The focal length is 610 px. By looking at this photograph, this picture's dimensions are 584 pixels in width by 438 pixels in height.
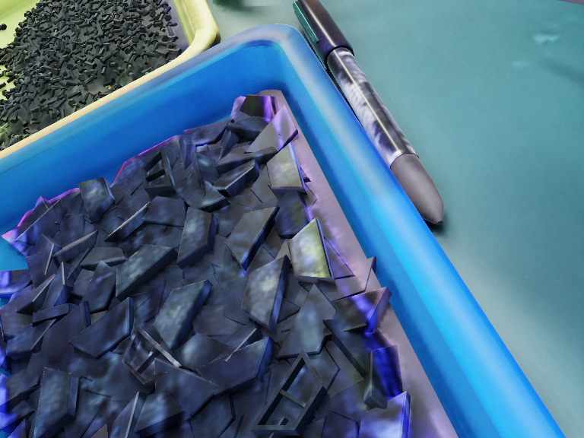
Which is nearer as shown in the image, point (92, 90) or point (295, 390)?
point (295, 390)

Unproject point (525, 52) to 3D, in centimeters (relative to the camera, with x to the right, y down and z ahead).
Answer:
(8.6, -6.1, 22.3)

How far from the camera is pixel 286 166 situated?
0.696 feet

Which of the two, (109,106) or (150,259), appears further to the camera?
(109,106)

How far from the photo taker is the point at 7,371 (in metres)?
0.211

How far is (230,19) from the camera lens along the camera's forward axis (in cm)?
31.7

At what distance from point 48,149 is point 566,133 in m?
0.196

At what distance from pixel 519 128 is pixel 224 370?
12.3 cm

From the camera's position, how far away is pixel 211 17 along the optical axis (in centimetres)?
27.3

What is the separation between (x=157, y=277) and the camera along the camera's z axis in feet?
0.686

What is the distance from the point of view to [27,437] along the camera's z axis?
0.187m

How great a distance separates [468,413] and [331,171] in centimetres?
9.7

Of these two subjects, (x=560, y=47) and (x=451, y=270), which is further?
(x=560, y=47)

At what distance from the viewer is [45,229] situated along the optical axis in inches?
9.60

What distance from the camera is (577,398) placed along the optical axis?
145 millimetres

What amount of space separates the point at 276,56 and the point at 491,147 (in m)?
0.091

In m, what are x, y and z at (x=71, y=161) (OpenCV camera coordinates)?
(-0.092, -0.024, 0.256)

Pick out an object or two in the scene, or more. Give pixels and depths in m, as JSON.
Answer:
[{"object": "dark angular chip", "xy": [185, 314], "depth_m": 0.187}]
